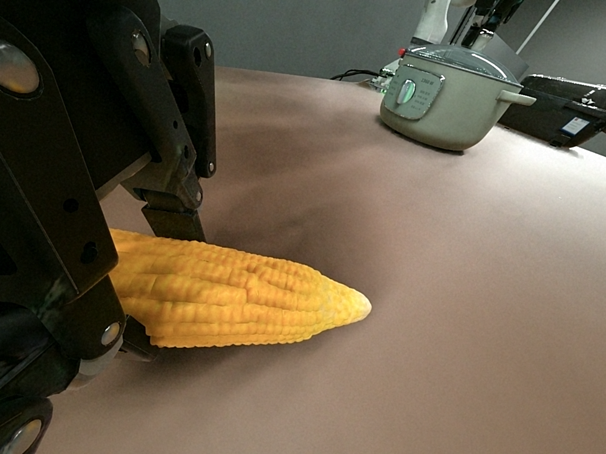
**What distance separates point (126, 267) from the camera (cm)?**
7

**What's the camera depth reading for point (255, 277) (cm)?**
8

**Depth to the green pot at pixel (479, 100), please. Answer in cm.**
34

